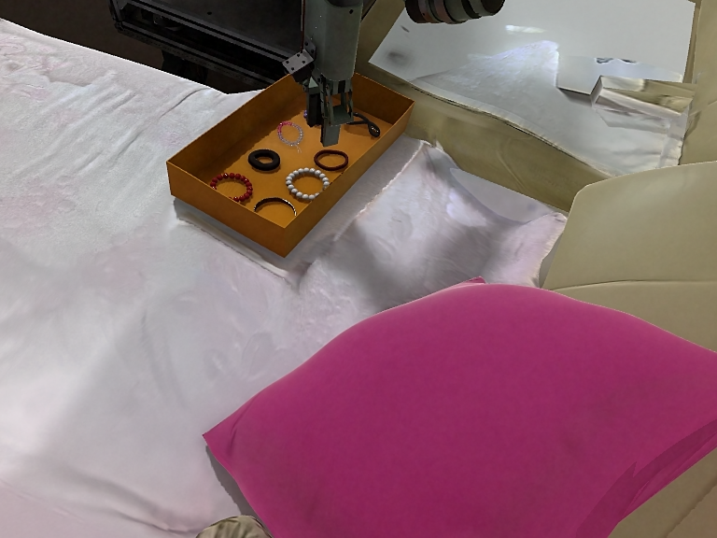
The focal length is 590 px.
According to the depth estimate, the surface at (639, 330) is 21.3 in from the camera.
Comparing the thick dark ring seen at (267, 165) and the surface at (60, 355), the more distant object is the thick dark ring seen at (267, 165).
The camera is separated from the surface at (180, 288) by 31.2 in.
